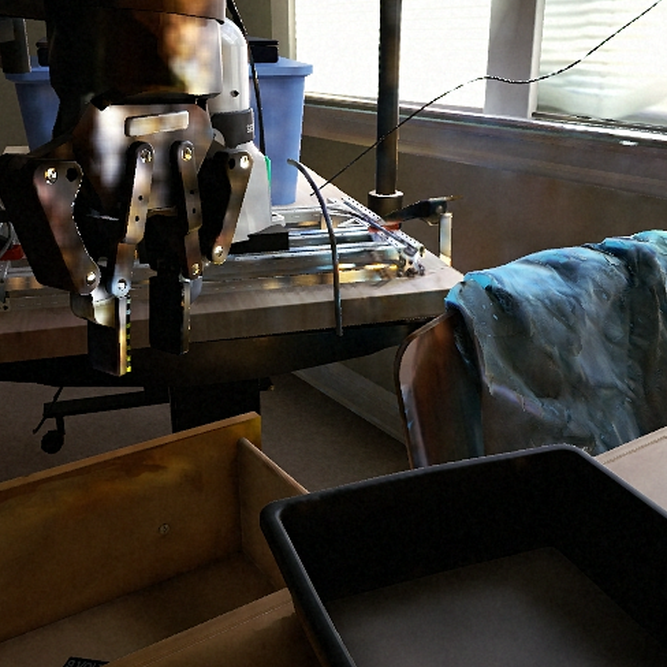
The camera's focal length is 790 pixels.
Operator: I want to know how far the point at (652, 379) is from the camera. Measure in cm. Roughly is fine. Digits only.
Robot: 64
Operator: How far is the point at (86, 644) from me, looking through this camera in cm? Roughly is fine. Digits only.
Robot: 56
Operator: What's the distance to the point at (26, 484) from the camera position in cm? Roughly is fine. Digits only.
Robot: 54
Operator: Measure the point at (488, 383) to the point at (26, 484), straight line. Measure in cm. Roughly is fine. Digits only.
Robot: 34
